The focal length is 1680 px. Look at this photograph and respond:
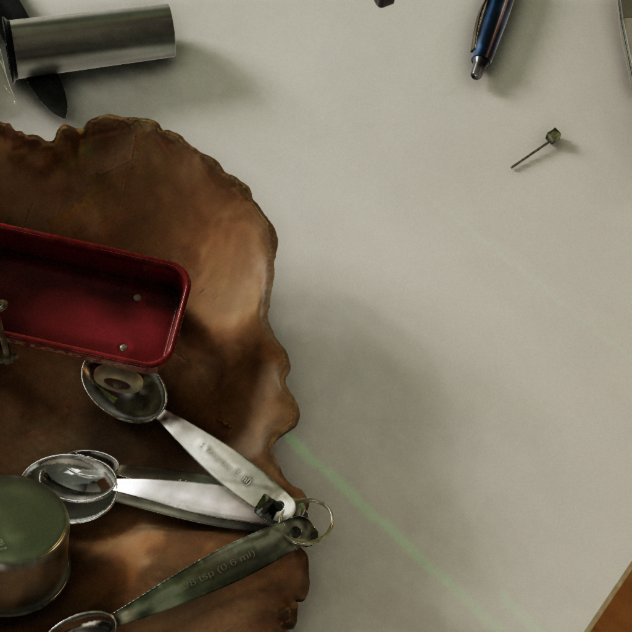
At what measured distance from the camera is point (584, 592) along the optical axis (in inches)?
28.46

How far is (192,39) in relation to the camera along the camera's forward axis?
857 mm

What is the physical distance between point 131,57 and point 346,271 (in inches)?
6.08

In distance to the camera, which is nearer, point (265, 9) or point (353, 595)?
point (353, 595)

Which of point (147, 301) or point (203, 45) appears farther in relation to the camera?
point (203, 45)

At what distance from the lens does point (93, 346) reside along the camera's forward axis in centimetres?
72.3

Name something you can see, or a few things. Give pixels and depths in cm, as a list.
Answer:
- toy cart (96, 299): 73.2 cm
- blue pen (497, 21): 85.5 cm
- silver spoon (255, 505): 68.0 cm

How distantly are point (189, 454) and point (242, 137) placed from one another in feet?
0.603

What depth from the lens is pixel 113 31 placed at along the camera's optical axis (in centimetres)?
82.3

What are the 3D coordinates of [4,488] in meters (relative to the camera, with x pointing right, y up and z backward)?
(-0.128, -0.071, -0.691)

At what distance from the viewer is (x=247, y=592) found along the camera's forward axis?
26.26 inches

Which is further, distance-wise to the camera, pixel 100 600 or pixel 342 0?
pixel 342 0

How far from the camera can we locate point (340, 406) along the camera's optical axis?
0.761 meters

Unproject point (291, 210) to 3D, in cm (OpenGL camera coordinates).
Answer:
(-1.2, 5.1, -81.0)

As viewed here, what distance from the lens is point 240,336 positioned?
738mm

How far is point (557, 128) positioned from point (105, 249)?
24.9 cm

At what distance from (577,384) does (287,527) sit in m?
0.175

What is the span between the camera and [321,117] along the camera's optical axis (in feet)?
2.746
